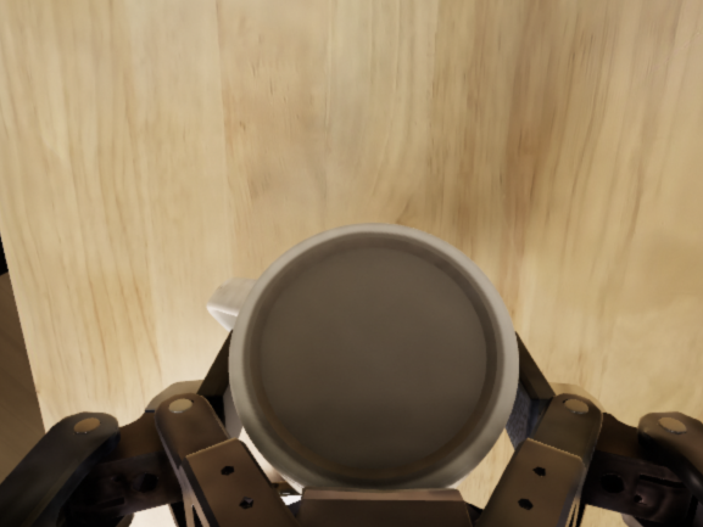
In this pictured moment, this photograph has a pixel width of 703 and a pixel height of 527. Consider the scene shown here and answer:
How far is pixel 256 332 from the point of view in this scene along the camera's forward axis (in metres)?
0.122

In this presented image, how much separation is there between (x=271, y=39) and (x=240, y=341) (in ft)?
0.552

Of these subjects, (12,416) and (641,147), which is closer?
(641,147)

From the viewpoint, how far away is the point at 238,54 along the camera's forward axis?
23.8 cm

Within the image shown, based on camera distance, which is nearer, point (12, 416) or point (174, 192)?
point (174, 192)

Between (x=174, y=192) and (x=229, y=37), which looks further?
(x=174, y=192)

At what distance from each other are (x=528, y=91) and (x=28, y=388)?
135.7 cm

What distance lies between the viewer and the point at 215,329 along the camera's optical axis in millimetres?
293

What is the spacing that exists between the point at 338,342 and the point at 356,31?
0.541 feet

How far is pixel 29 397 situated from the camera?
1.223 m

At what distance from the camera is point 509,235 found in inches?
9.89

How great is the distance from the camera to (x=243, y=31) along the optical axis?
234mm

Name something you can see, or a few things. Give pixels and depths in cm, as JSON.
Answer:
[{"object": "white mug", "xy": [353, 334], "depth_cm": 12.2}]

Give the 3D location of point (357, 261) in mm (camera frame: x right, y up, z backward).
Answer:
(2, 1, -130)

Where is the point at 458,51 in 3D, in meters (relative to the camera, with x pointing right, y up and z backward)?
(0.049, 0.096, -0.225)

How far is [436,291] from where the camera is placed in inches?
4.94

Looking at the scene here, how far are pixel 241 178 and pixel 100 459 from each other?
17.6cm

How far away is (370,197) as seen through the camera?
0.254 metres
